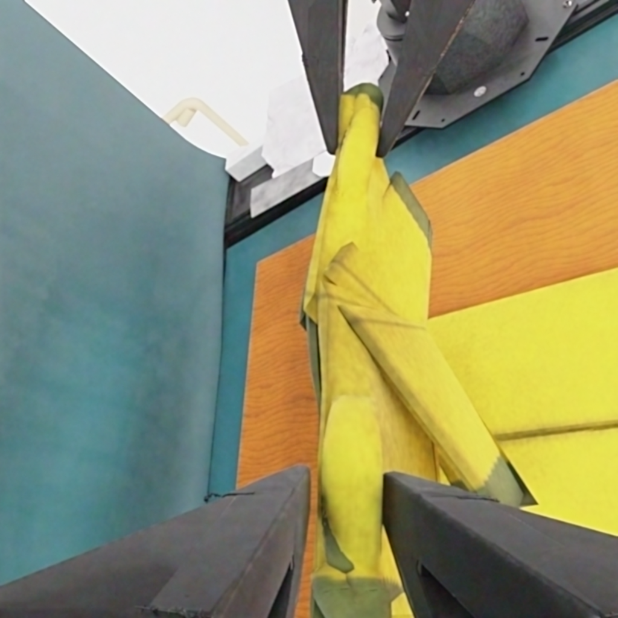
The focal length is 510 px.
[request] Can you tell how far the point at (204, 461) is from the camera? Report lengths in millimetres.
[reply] 550 millimetres
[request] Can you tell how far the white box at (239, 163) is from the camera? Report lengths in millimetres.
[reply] 780 millimetres
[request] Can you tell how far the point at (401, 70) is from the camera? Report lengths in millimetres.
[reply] 154 millimetres
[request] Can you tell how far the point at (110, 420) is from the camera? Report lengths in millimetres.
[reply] 511 millimetres
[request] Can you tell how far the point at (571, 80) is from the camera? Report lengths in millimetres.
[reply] 479 millimetres
